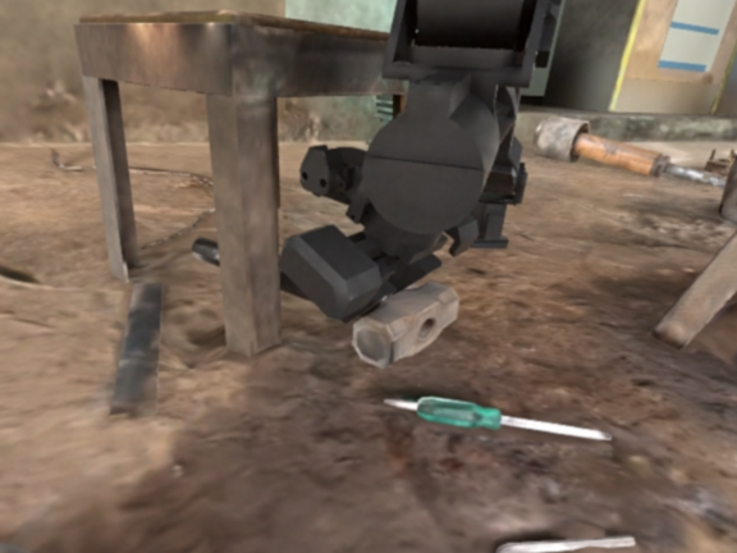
between the spot at pixel (x=433, y=88) and the green screwdriver at (x=488, y=416) which is further from camera
The green screwdriver at (x=488, y=416)
Distance, the orange shaft at (x=599, y=152) to the flat steel bar at (x=142, y=332)? In centimetres, please. Round it. Write numbers in words.
One hundred fifty-seven centimetres
If you measured straight from the green screwdriver at (x=488, y=416) to the hammer at (x=390, y=329) with a ruler, what would you get? In centimetres, please. Round it. Write numbers in words.
Ten centimetres
Camera-to-spot at pixel (x=511, y=231) range? In centimetres, please. Round it. Write numbers in words.
Eighty-three centimetres
